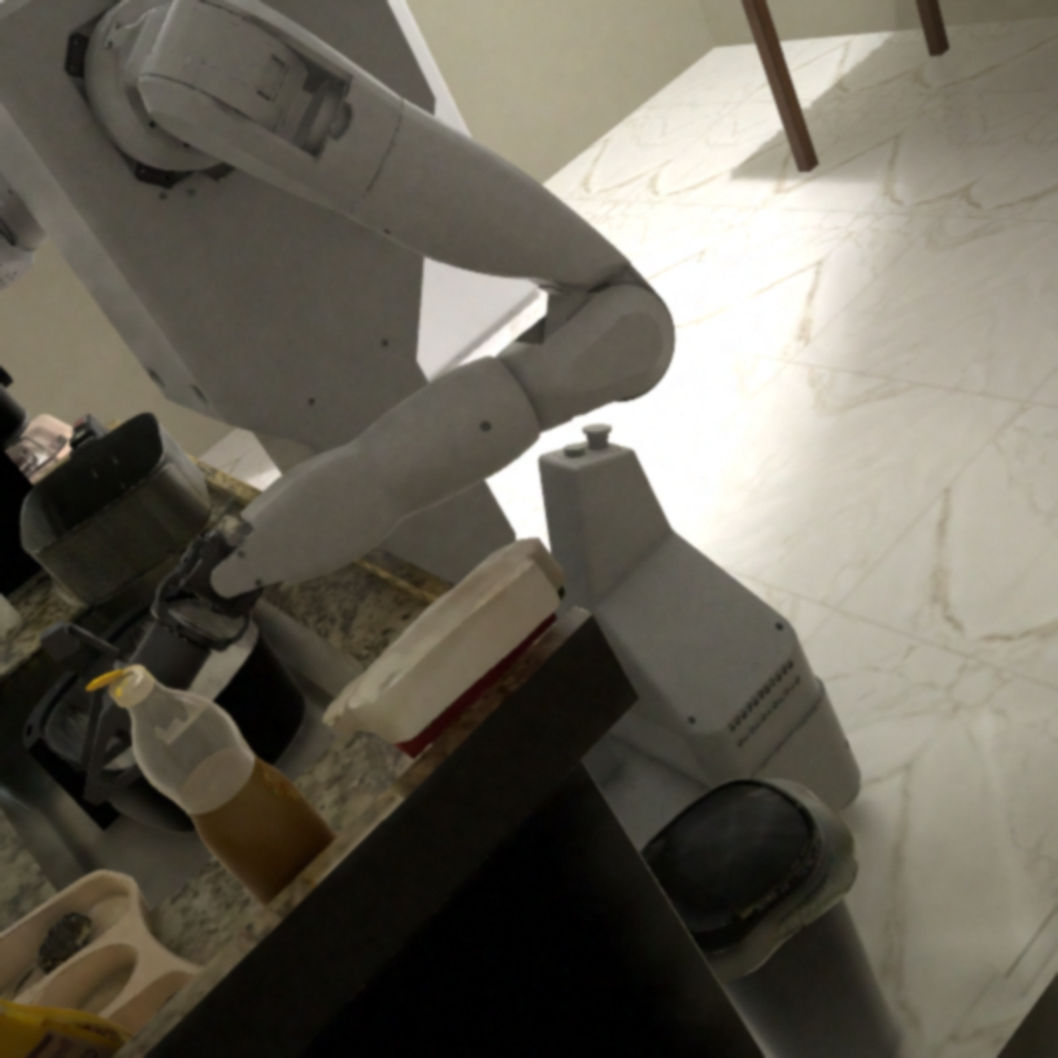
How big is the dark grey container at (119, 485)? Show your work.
True size ≈ 21.0 cm
Endpoints: (37, 560), (178, 445)
Apparent size = √((178 − 37)² + (560 − 445)²) = 182 px
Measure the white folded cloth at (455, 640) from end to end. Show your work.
True size ≈ 18.8 cm
Endpoints: (353, 732), (551, 556)
Apparent size = √((551 − 353)² + (732 − 556)²) = 265 px
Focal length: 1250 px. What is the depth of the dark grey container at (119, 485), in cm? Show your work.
Depth = focal length × true size ÷ apparent size = 1250 × 21.0 ÷ 182 = 144.2 cm
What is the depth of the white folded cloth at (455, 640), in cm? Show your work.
Depth = focal length × true size ÷ apparent size = 1250 × 18.8 ÷ 265 = 88.7 cm
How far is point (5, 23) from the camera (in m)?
1.054
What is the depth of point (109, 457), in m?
1.561
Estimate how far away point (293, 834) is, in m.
0.852
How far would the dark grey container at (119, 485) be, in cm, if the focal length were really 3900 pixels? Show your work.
Depth = focal length × true size ÷ apparent size = 3900 × 21.0 ÷ 182 = 450.0 cm
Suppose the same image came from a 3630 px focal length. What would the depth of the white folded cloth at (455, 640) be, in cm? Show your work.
Depth = focal length × true size ÷ apparent size = 3630 × 18.8 ÷ 265 = 257.5 cm
